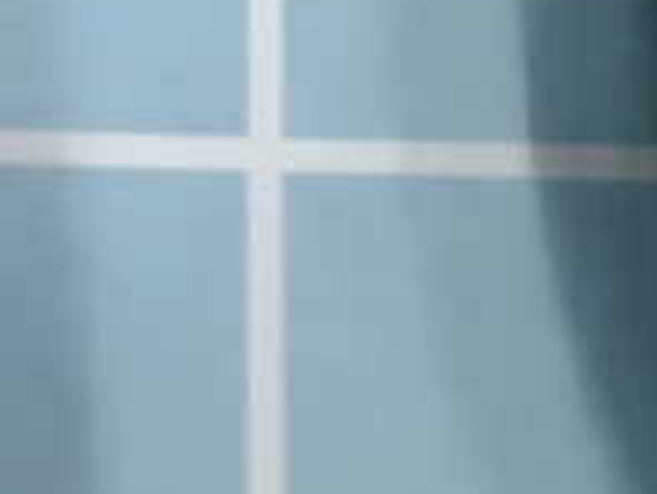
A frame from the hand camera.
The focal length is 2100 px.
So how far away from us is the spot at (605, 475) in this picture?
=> Approximately 6.7 inches.
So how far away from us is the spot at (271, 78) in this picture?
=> Approximately 6.8 inches.
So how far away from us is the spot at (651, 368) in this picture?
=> Approximately 6.8 inches.
